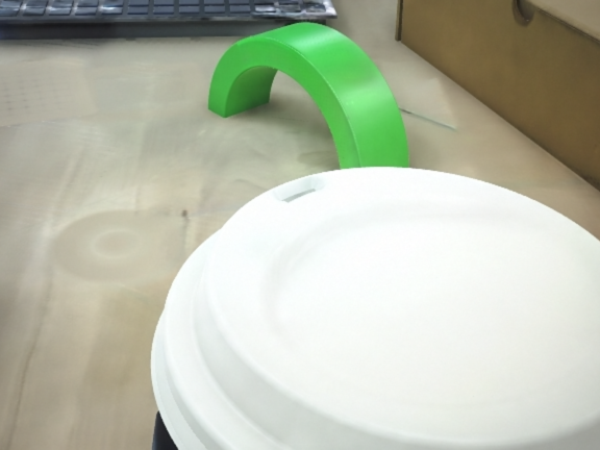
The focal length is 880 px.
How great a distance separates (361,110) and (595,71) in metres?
0.137

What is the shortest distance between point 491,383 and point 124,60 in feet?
1.973

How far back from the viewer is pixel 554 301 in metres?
0.132

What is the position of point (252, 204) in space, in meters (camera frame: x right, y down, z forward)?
(-0.008, -0.003, 0.147)

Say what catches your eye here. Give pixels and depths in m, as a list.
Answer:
- green arch block [350,109]: 0.508 m

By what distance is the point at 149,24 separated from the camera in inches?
28.02

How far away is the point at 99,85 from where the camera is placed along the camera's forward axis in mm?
637

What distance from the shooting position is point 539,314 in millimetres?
129

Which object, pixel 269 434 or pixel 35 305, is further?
pixel 35 305

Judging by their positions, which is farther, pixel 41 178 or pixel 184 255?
pixel 41 178

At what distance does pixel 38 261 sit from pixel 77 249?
0.022 meters

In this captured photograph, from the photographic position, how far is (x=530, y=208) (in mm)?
152

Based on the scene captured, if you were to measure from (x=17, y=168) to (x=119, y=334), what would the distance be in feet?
0.578

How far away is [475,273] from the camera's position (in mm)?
136

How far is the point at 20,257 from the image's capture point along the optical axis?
456 millimetres

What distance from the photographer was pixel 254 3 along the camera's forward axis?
73.0 centimetres

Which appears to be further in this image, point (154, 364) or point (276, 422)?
point (154, 364)

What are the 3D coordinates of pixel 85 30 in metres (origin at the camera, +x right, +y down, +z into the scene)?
(-0.173, -0.157, 0.708)
